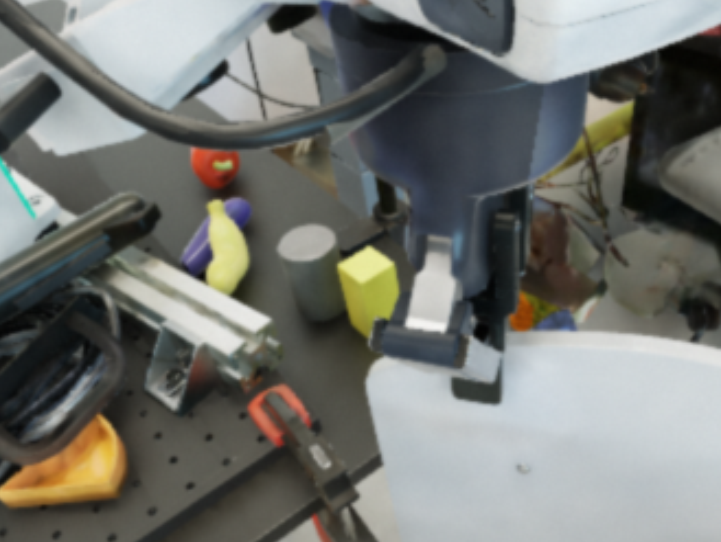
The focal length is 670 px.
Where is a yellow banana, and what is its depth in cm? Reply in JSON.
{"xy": [226, 231], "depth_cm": 56.3}
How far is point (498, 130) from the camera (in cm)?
17.7
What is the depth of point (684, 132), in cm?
146.8
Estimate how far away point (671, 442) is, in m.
0.287
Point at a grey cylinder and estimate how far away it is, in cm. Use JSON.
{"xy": [305, 260], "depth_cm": 48.0}
